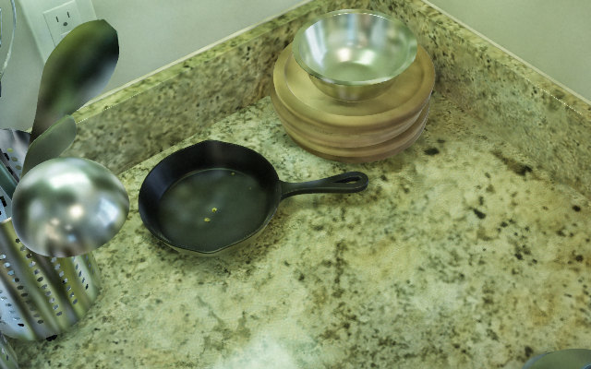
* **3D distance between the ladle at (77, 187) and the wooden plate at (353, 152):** 38 cm
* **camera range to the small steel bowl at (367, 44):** 84 cm
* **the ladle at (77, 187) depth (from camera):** 51 cm
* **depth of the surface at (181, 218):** 79 cm
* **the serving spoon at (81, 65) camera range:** 58 cm
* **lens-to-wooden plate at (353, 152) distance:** 81 cm
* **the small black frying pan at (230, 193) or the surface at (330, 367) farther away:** the small black frying pan at (230, 193)
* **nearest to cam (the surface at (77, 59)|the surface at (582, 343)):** the surface at (77, 59)
